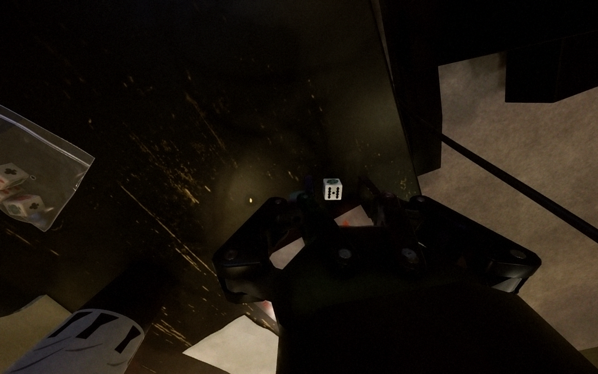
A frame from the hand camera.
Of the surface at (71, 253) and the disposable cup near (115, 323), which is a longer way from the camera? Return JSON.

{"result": "surface at (71, 253)"}

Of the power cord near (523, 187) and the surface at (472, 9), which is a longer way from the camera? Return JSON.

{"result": "surface at (472, 9)"}

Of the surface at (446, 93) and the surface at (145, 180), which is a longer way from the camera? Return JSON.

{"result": "surface at (446, 93)"}

